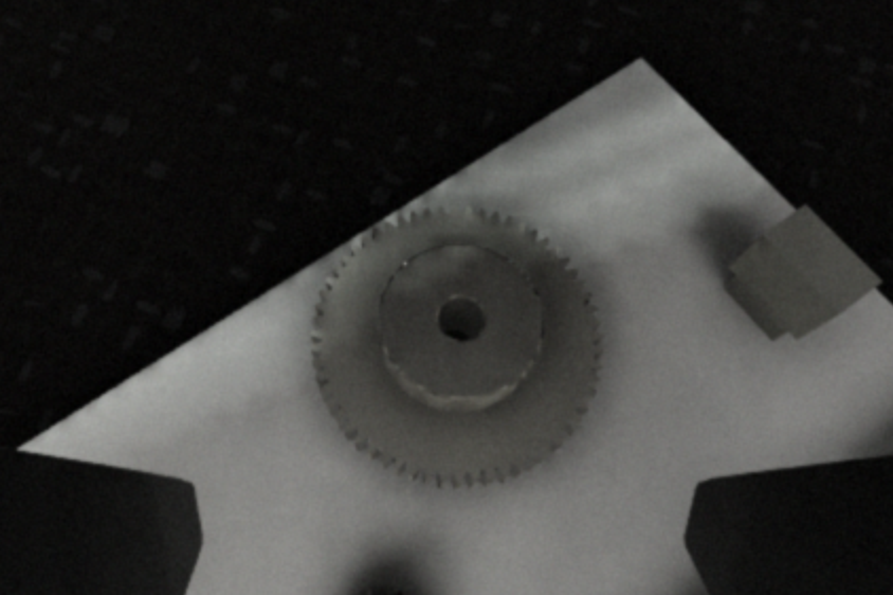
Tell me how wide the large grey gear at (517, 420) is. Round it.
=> 0.06 metres
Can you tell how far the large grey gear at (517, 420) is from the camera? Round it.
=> 0.14 metres
